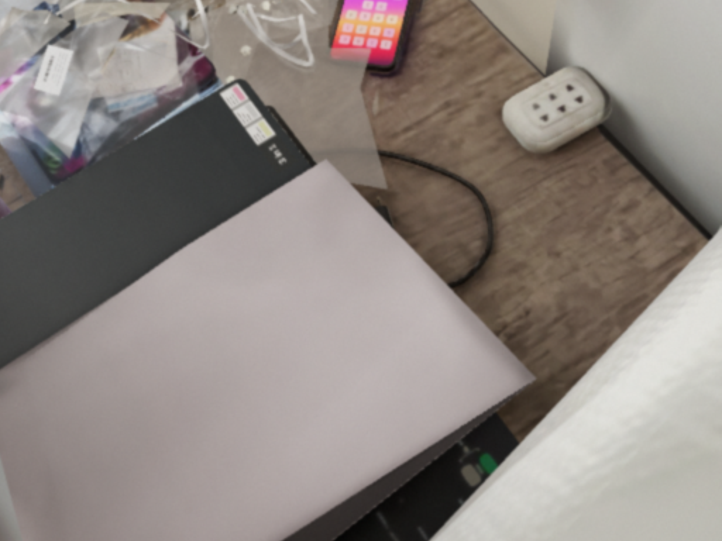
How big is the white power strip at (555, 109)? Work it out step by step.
Actual size ~ 9.6 cm
Edge pixels: (513, 134), (600, 85)
Size in pixels = sqrt((600 - 513)**2 + (134 - 85)**2) = 100 px
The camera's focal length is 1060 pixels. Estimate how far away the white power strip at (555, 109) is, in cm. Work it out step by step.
Depth = focal length * actual size / size in pixels = 1060 * 9.6 / 100 = 101.8 cm
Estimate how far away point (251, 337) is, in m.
0.81
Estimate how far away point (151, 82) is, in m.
1.11
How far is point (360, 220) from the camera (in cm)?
83.8
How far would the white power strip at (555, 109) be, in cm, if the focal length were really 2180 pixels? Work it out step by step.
Depth = focal length * actual size / size in pixels = 2180 * 9.6 / 100 = 209.3 cm
